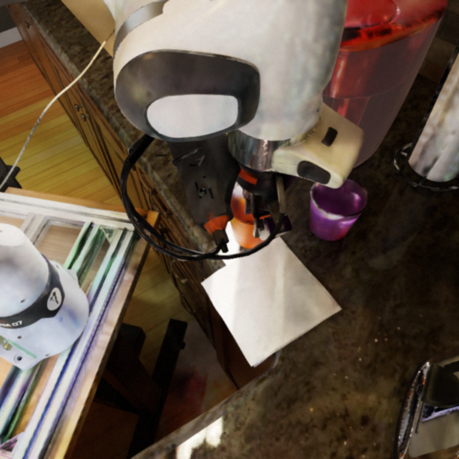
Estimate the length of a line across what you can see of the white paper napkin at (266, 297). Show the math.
Physical span ≈ 15.4 cm
Endpoints: (226, 325), (308, 270)
Span in pixels = √((308 - 226)² + (325 - 270)²) = 99 px
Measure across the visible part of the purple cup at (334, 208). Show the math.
Physical span ≈ 7.9 cm
Endpoints: (310, 208), (365, 208)
Span in pixels = 365 - 310 = 55 px
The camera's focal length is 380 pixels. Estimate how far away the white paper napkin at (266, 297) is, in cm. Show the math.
Distance from the camera = focal length × physical span / span in pixels = 380 × 15.4 / 99 = 59.1 cm
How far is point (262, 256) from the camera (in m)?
0.613
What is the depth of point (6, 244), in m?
0.440
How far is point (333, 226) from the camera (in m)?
0.575
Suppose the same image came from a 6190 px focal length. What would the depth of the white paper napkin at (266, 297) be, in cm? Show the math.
Distance from the camera = focal length × physical span / span in pixels = 6190 × 15.4 / 99 = 962.9 cm
